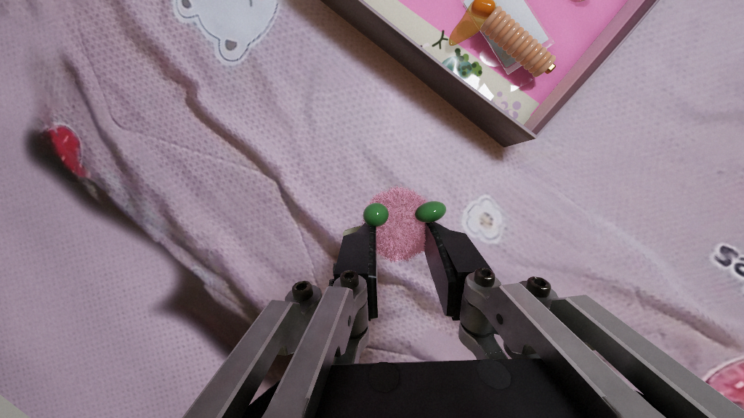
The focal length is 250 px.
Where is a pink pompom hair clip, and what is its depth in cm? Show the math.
Location: (396, 216)
Opposite edges: (366, 205), (424, 237)
Size in pixels = √((424 − 366)² + (237 − 205)²) = 66 px
True size ≈ 3.2 cm
Depth = focal length × true size / size in pixels = 250 × 3.2 / 66 = 12.1 cm
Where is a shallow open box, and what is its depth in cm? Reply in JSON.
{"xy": [418, 56], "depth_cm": 17.9}
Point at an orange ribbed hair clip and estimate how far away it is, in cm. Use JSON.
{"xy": [482, 16], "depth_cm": 18.9}
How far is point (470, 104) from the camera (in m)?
0.190
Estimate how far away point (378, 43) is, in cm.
21.0
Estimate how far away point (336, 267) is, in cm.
8.3
